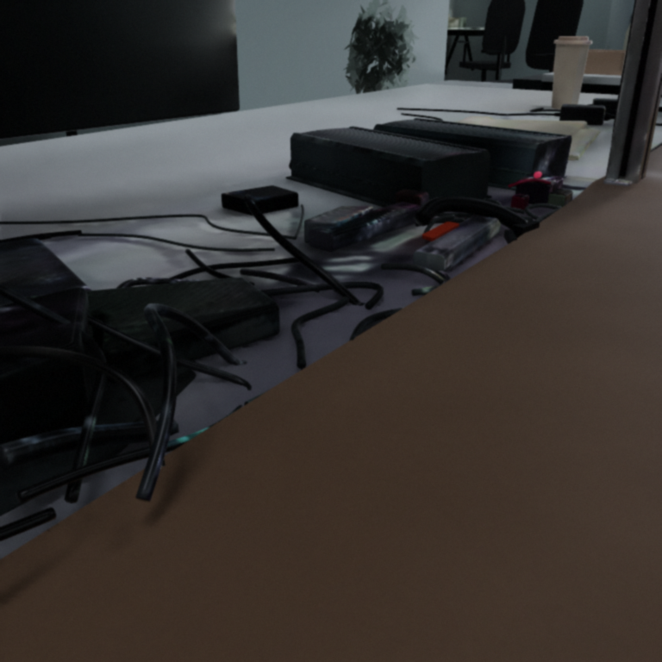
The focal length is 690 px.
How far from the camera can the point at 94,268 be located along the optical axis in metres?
0.60

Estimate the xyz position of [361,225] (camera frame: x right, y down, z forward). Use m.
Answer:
(0.029, -0.100, 0.660)

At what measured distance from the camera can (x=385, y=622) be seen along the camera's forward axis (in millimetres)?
240

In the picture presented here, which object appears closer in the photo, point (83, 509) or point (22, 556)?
point (22, 556)

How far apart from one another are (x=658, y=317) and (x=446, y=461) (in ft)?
0.81

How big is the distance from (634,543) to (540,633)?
67mm

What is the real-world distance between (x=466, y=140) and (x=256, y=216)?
0.44 metres

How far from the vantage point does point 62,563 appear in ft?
0.87

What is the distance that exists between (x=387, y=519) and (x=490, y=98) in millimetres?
1782

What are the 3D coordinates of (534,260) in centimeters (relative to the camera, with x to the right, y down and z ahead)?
(17.6, -6.1, 59.9)

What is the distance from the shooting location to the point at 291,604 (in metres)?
0.25

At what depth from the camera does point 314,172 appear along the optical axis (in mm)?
894

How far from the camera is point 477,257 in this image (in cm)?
62.9

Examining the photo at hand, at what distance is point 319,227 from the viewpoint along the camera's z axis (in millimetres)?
650

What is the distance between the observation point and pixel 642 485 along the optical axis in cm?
31.1

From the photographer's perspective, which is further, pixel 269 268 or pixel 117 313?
pixel 269 268

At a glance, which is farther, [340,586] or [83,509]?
[83,509]
